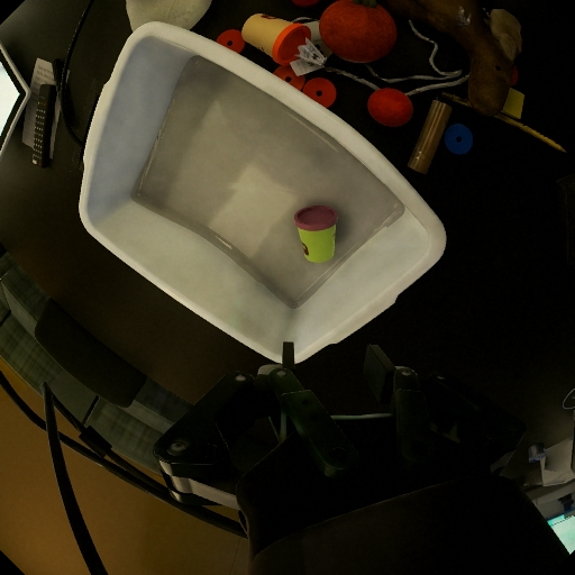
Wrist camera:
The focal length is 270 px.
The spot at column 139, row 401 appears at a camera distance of 144.6 centimetres.
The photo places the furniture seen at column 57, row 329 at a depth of 60.6 centimetres.
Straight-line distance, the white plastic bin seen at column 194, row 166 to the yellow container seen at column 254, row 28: 18.7 centimetres.
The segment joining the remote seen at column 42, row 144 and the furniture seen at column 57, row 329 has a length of 56.6 centimetres.
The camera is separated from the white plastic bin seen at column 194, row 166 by 30.8 centimetres.
